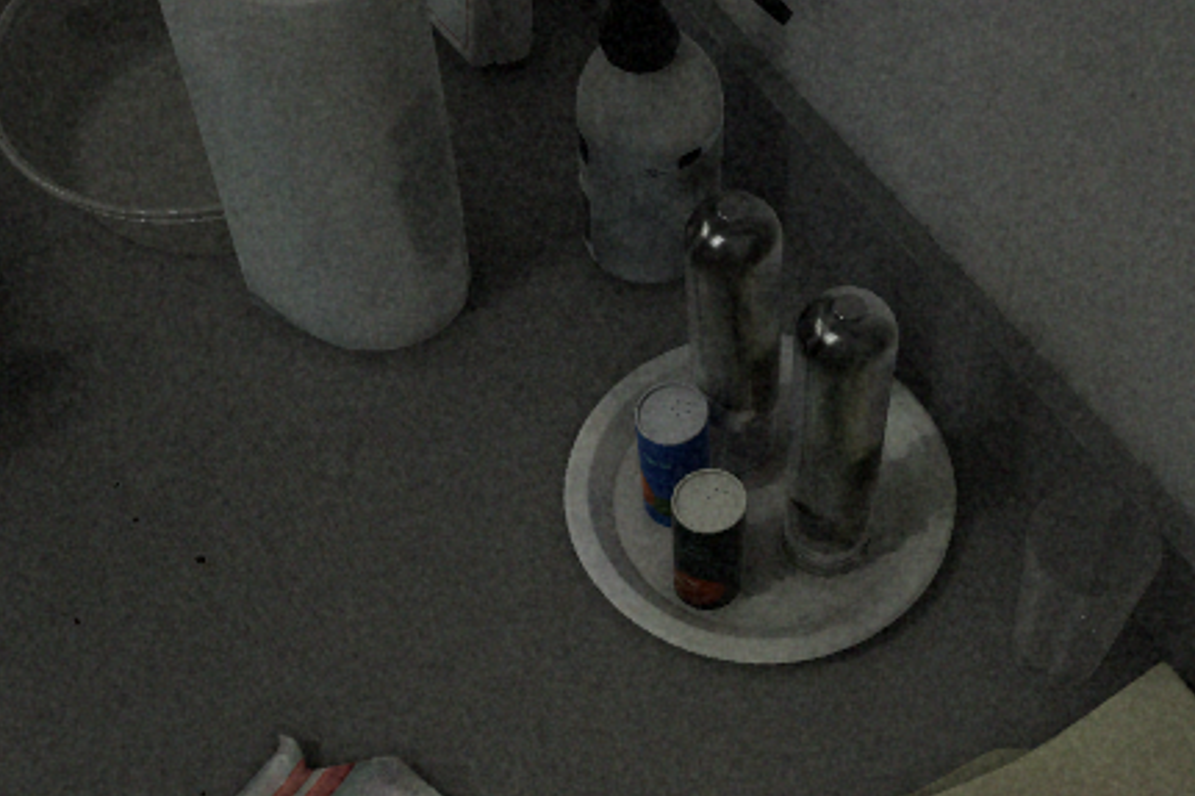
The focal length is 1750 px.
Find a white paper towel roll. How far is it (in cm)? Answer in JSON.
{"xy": [270, 20], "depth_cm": 86.7}
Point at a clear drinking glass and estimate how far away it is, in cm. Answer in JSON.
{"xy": [1068, 597], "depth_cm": 89.1}
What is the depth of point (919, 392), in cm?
109.1
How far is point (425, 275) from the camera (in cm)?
105.7
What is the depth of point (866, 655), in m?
1.003
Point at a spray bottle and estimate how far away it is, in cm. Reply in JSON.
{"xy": [630, 134], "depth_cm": 101.4}
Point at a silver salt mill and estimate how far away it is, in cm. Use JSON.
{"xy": [733, 386], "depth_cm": 96.1}
